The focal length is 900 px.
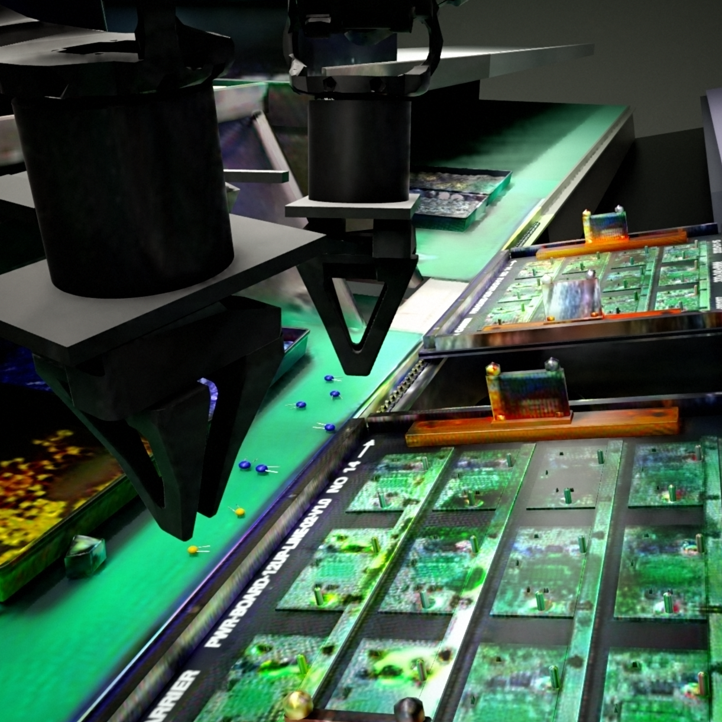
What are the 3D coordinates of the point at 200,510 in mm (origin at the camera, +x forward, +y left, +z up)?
(334, 60, -56)

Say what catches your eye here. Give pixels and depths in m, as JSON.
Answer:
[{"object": "board rack", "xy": [608, 285], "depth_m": 0.770}, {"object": "green circuit boards", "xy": [677, 560], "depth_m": 0.345}]

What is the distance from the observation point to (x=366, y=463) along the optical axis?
1.641 feet

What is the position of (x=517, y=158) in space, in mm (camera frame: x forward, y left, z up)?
(1759, -305, 395)

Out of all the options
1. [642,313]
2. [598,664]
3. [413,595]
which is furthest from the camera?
[642,313]

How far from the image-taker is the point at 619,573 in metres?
0.344

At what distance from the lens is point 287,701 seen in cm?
24.1

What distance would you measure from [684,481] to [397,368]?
28.4 cm

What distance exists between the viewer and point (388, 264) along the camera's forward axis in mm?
488

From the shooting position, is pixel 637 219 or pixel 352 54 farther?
pixel 637 219

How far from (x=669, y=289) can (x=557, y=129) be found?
5.471 ft

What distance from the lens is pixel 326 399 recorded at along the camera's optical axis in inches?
23.87

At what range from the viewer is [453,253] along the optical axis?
1.005 m

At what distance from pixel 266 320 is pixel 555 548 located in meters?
0.164

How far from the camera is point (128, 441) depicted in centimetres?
31.1

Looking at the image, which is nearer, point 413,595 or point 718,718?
point 718,718

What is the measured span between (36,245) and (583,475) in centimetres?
26.6

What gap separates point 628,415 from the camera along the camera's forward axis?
474mm
